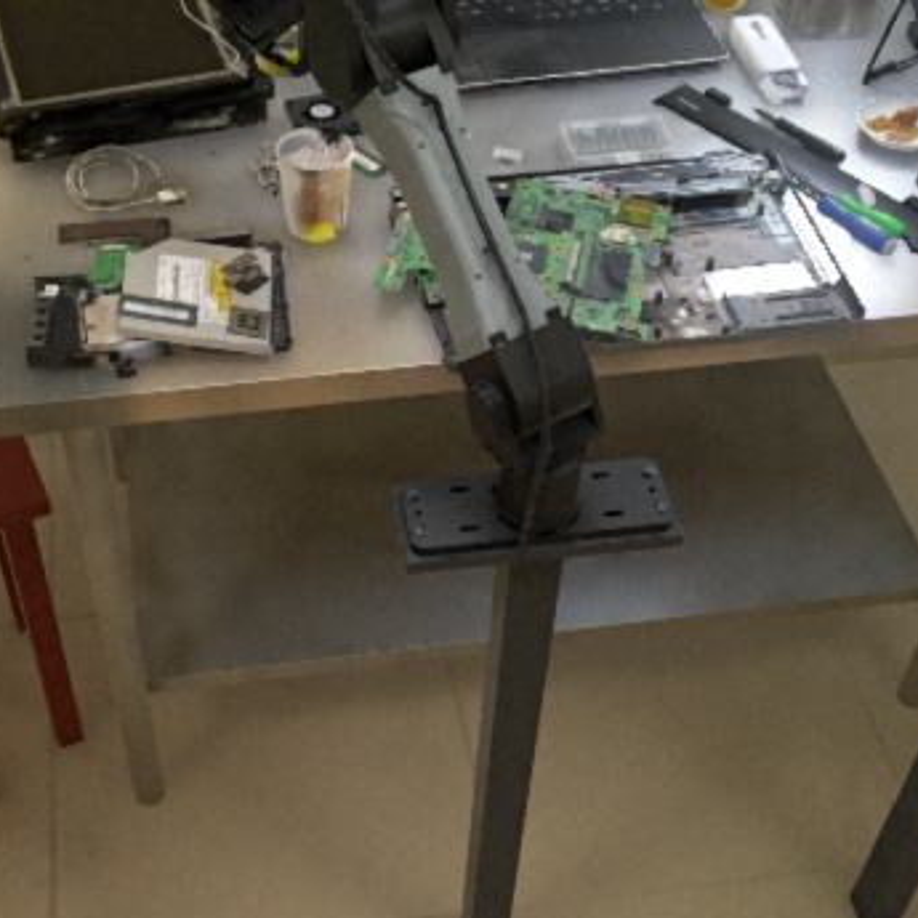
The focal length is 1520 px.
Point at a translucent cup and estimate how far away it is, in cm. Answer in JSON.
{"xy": [307, 166], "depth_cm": 135.0}
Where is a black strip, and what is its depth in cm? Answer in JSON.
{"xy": [799, 163], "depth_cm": 146.4}
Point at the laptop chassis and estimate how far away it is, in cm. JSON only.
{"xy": [730, 208], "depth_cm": 142.0}
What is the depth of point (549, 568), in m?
1.176
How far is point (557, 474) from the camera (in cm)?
108.6
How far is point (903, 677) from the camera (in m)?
1.931
